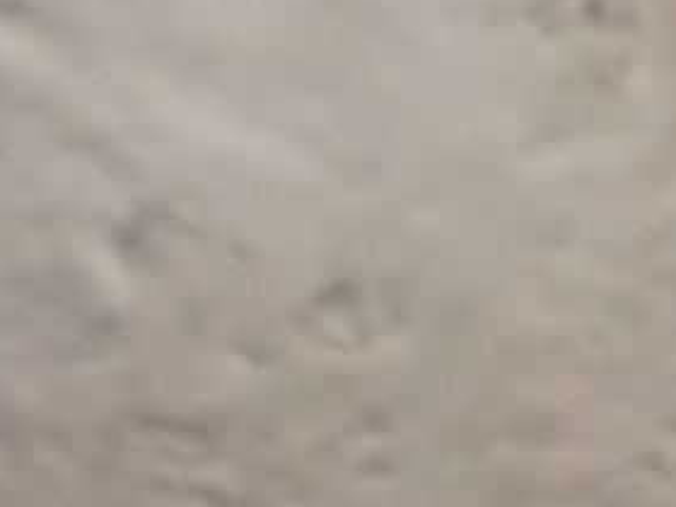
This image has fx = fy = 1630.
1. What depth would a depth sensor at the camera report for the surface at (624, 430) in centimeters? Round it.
The depth is 19 centimetres.
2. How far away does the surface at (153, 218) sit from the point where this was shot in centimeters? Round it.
17 centimetres, roughly.
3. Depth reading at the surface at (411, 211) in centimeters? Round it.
Approximately 18 centimetres.
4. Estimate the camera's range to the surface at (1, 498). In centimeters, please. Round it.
The surface at (1, 498) sits about 18 centimetres away.
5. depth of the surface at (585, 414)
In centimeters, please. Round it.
19 centimetres.
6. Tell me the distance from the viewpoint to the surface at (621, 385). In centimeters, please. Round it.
Looks like 19 centimetres.
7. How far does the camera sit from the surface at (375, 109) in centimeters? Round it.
18 centimetres or so.
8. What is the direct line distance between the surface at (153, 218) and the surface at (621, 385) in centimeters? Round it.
About 6 centimetres.
